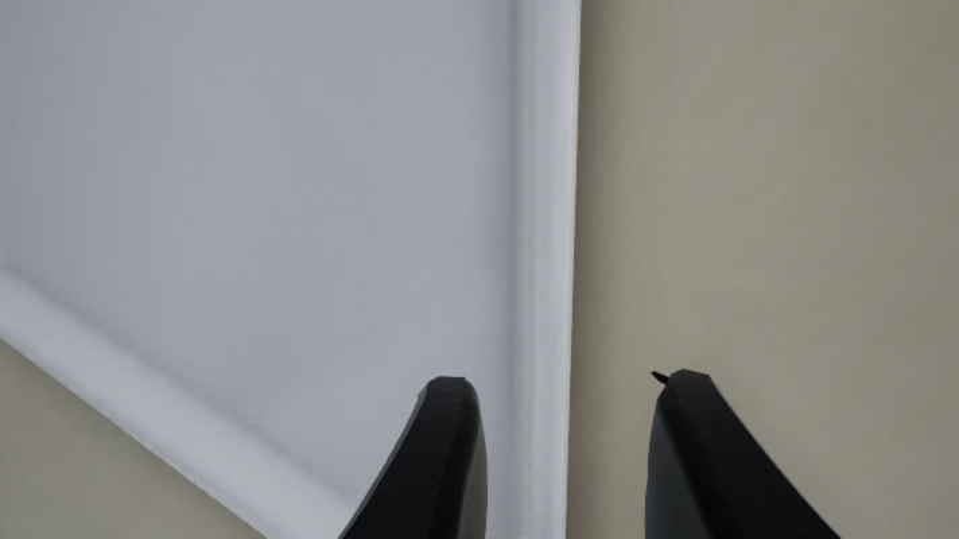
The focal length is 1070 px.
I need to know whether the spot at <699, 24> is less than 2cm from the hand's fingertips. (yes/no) no
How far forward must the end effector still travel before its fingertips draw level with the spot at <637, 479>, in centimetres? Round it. 5cm
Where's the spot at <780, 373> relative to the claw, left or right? right
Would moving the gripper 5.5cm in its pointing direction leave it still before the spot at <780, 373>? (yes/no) no
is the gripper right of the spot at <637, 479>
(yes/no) no
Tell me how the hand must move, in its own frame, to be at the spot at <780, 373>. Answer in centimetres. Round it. 3cm to the right, then 1cm down, then 3cm forward
